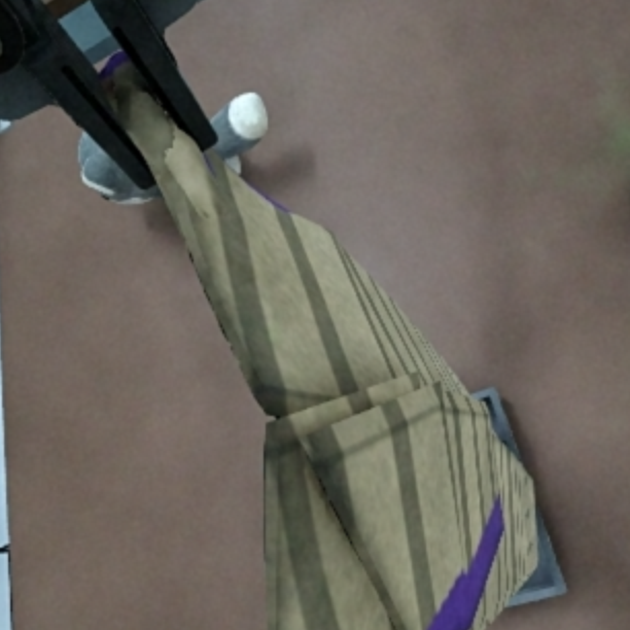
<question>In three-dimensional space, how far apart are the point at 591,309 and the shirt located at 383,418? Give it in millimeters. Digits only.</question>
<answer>527</answer>
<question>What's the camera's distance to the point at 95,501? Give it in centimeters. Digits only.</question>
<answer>75.0</answer>
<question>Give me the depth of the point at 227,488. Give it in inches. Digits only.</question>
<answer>26.4</answer>
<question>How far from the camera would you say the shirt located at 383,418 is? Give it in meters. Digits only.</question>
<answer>0.120</answer>
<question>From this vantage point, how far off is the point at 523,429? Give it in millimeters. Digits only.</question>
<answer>547</answer>
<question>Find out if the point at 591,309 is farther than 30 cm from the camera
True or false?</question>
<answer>True.</answer>
